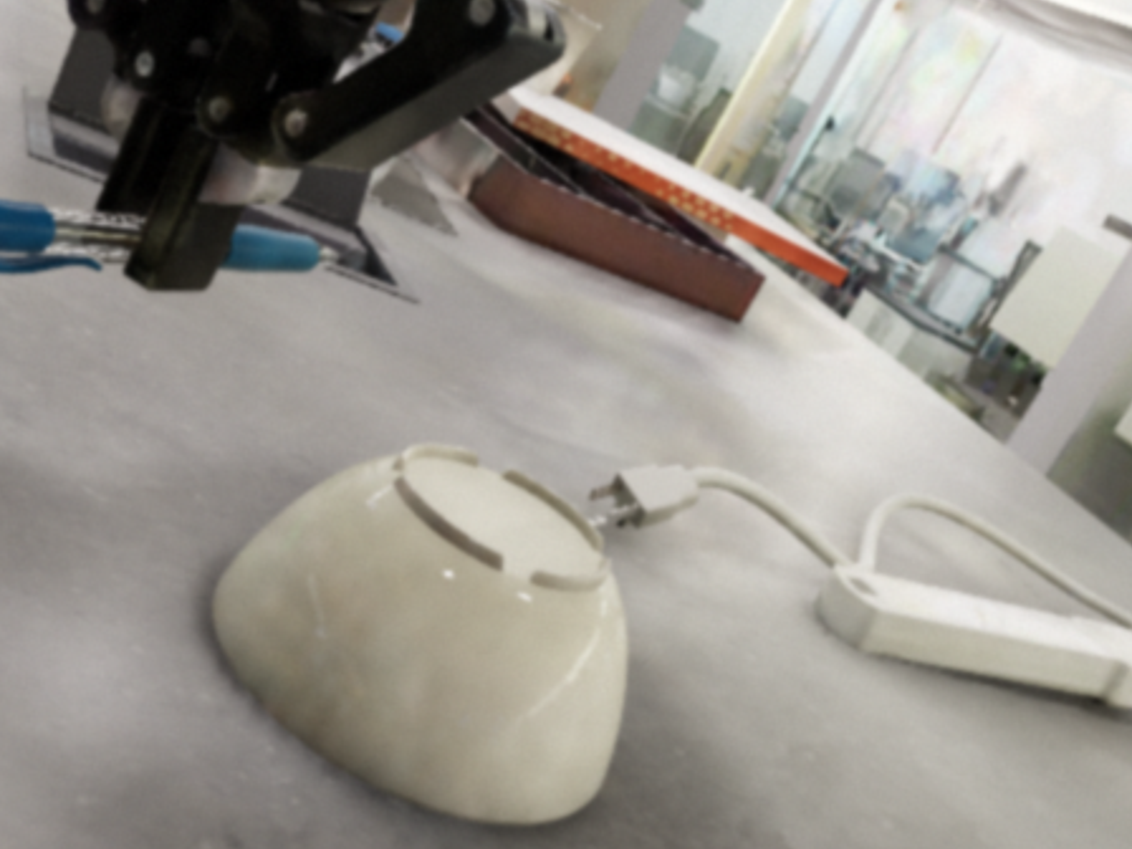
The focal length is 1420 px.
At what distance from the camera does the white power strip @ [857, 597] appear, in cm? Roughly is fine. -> 66 centimetres
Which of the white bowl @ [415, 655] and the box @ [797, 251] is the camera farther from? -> The box
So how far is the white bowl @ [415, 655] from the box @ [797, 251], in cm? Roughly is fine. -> 118 centimetres
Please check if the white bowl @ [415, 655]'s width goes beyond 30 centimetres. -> Nope
